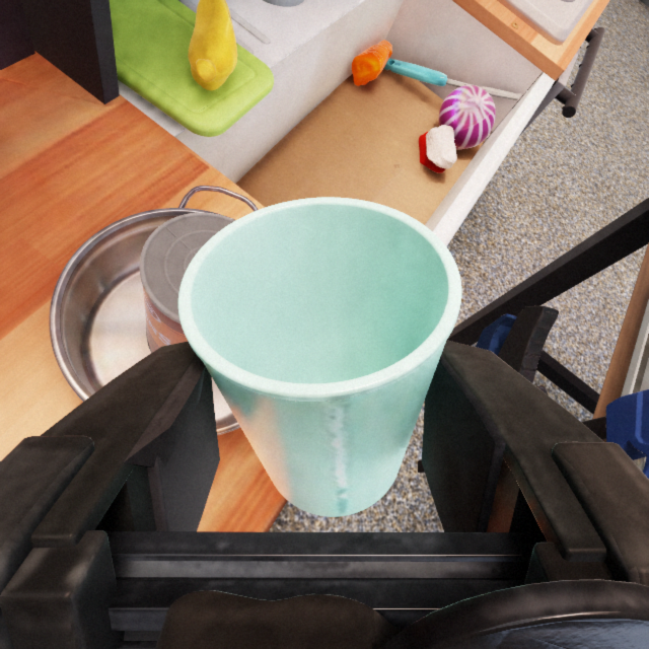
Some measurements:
> From where this photo was taken, how far away is the orange toy carrot at pixel <371, 59>? Reply in plain English.
Estimated at 41.6 cm.
> I'd like the distance from the camera to the yellow toy banana at pixel <216, 51>. Reply in plain English.
Looks like 23.6 cm.
> depth of the mint green cup at pixel <295, 284>
Reply in plain English.
It's about 10.5 cm away.
> Looking at this photo, is pixel <450, 486> farther from the camera than the utensil at pixel <399, 68>?
no
